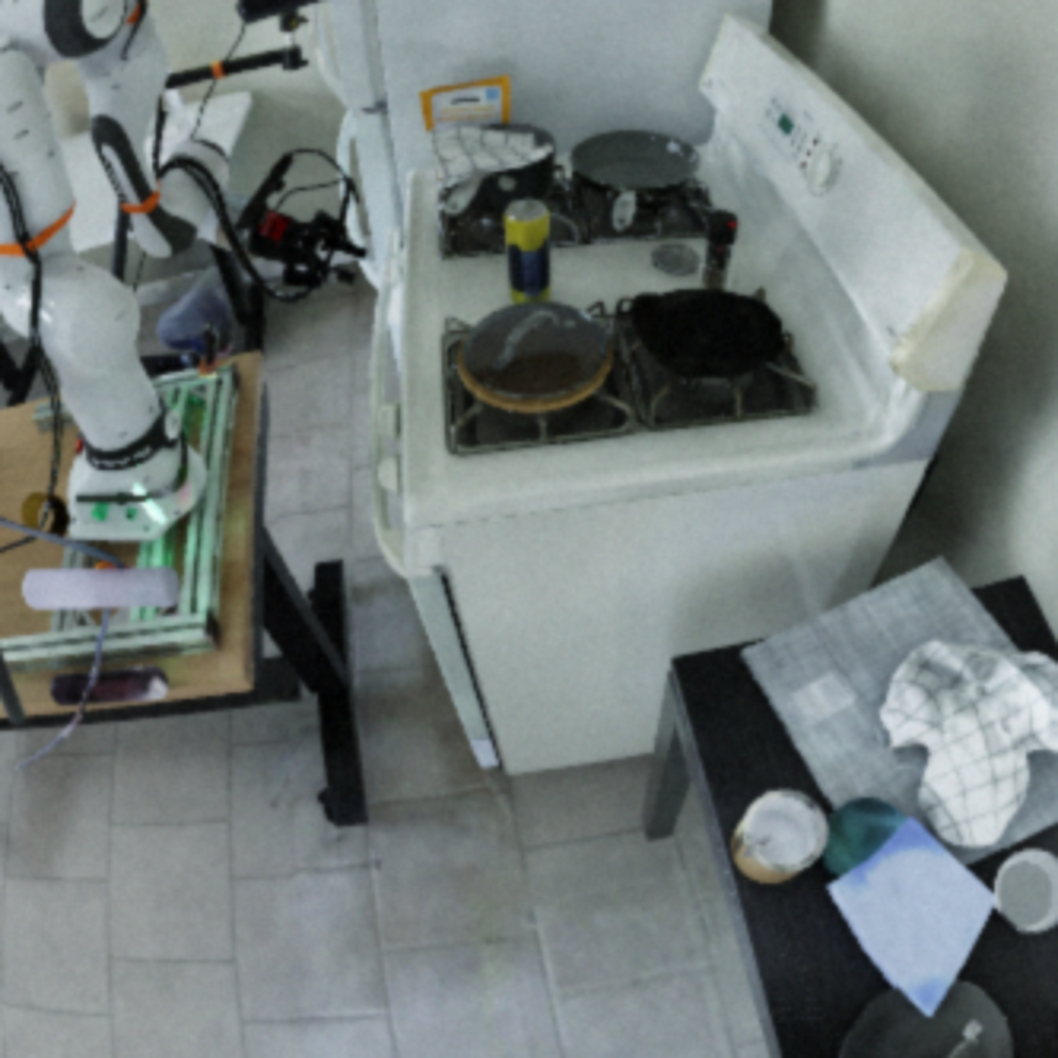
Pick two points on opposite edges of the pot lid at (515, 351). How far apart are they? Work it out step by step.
Actual span ≈ 16.6 cm
Edges: (463, 351), (606, 351)
Span in the image = 606 - 463 = 143 px
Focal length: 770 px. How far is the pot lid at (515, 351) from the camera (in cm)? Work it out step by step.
Distance from the camera = focal length × actual span / span in the image = 770 × 16.6 / 143 = 89.4 cm
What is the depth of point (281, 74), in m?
2.068
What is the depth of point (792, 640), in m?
0.877
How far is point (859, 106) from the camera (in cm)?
117.2
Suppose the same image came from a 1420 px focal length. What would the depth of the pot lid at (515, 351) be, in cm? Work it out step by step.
Distance from the camera = focal length × actual span / span in the image = 1420 × 16.6 / 143 = 164.8 cm
